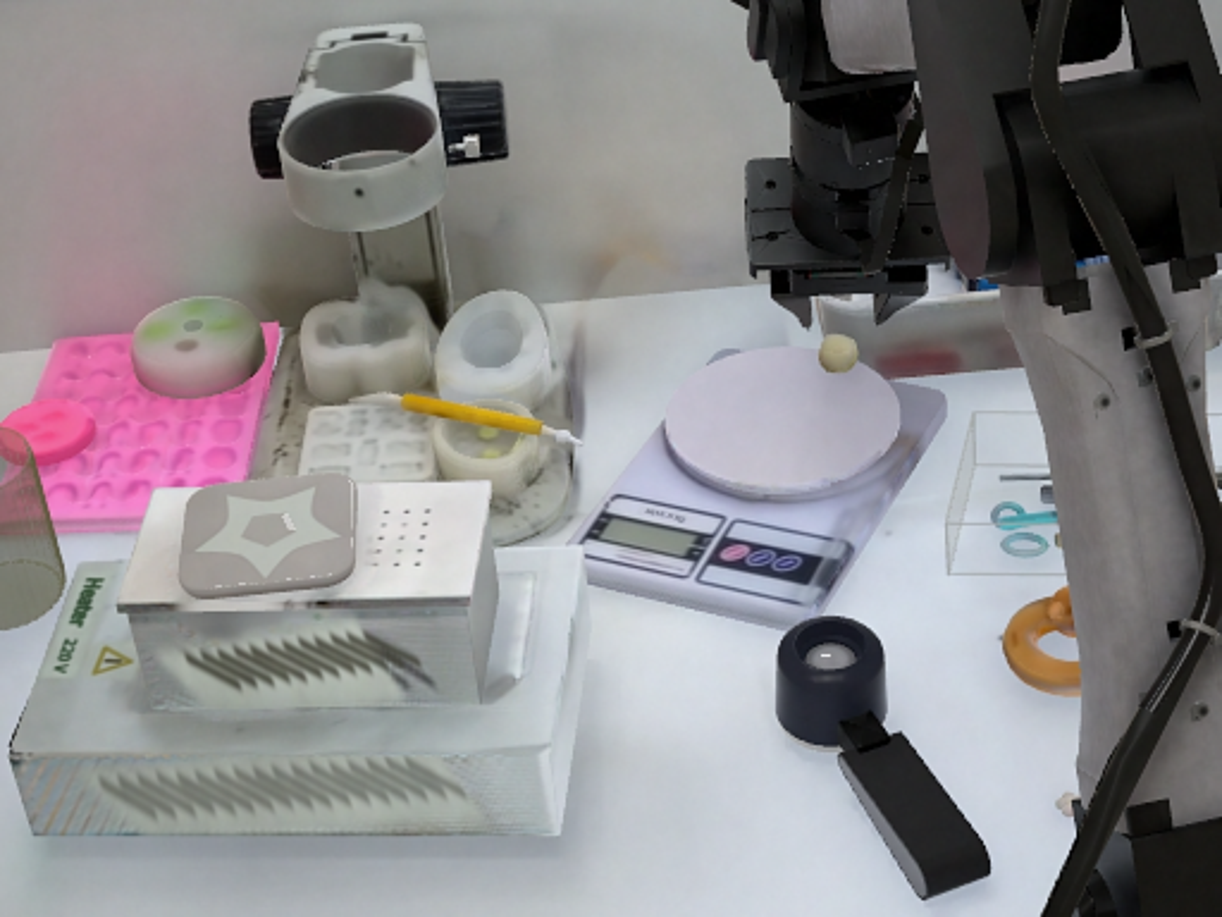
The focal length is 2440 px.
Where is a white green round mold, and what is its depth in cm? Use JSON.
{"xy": [192, 352], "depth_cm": 137.5}
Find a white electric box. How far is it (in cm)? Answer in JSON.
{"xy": [352, 736], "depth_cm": 106.4}
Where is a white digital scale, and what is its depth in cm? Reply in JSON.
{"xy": [786, 490], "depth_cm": 126.1}
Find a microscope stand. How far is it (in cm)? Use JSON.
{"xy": [368, 99], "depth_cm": 125.5}
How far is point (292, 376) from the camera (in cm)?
138.3
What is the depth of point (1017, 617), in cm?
117.0
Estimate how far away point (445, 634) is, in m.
1.05
